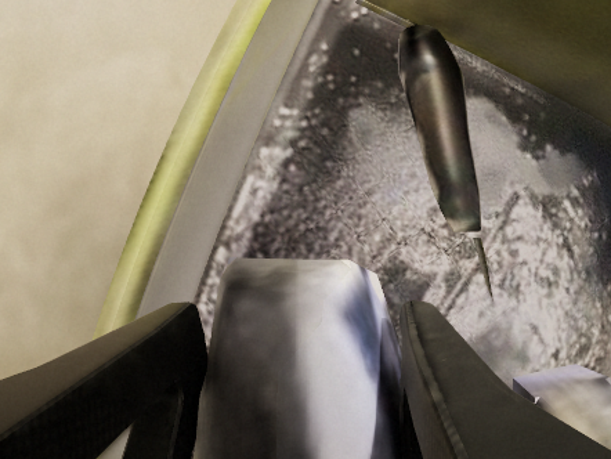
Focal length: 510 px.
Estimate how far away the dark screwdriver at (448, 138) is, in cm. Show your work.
Actual span ≈ 13.2 cm
Edges: (416, 25), (475, 232)
Span in pixels = sqrt((475 - 416)^2 + (232 - 25)^2) = 215 px
Distance from the camera = focal length * actual span / span in pixels = 510 * 13.2 / 215 = 31.3 cm
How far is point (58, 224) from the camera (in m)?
0.261
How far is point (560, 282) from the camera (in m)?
0.328
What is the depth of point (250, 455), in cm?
5.3
